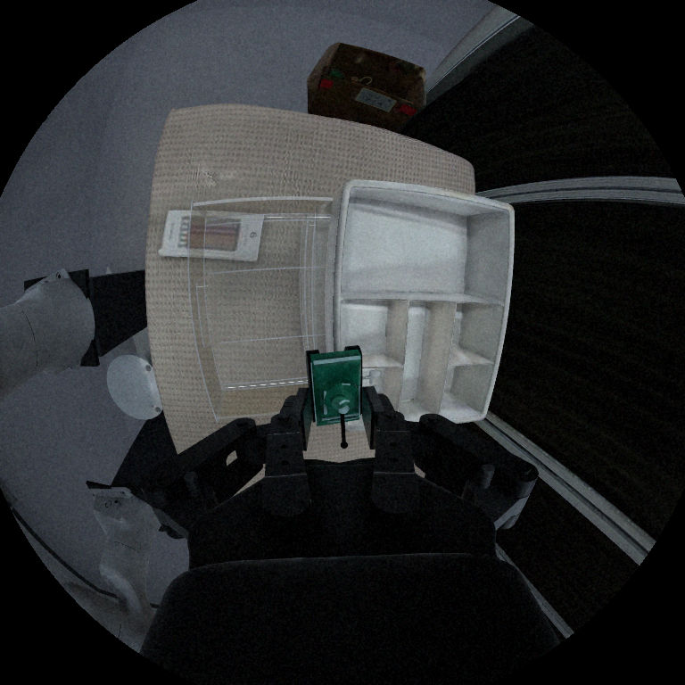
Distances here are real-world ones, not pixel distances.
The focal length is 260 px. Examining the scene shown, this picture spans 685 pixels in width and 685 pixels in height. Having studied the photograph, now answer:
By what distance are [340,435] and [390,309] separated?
0.346 meters

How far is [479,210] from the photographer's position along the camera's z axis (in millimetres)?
190

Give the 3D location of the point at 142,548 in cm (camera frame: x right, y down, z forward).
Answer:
(-44.1, 45.5, 30.5)

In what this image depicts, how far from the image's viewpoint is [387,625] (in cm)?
1.3

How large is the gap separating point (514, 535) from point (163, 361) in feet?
2.899

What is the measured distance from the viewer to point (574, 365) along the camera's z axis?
288 mm

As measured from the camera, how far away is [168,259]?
1.017 feet

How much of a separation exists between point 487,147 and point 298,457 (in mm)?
773

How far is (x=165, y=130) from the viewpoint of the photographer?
236 millimetres

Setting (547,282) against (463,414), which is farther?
(547,282)

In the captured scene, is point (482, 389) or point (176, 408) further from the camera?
point (176, 408)

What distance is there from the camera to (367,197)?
191mm

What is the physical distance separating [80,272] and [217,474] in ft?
1.493

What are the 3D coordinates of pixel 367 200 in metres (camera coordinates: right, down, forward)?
(0.021, -0.120, 0.193)

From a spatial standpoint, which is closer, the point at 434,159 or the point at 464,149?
the point at 434,159

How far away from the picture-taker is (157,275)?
1.022 ft

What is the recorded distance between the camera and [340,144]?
0.326 m
